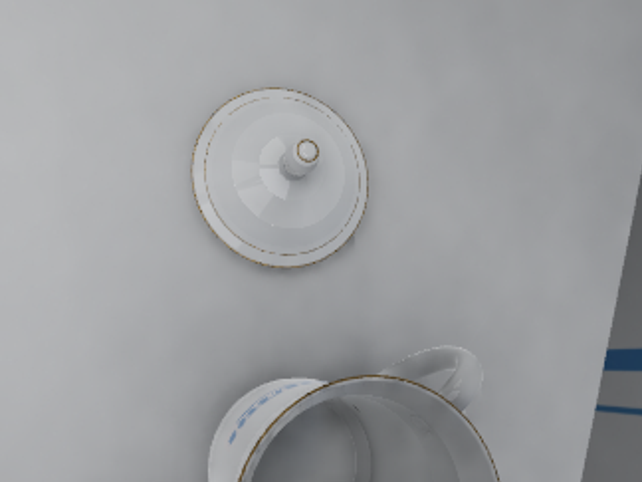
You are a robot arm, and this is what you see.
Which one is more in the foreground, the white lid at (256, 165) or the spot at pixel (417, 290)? white lid at (256, 165)
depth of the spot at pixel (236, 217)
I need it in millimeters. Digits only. 257
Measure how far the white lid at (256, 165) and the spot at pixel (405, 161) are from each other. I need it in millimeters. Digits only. 89
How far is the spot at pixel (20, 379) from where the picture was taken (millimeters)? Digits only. 222
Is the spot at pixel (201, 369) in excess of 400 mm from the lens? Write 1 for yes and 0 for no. 0
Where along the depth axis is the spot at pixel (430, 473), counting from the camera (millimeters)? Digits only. 206
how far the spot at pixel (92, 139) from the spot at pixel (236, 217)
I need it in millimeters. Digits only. 77
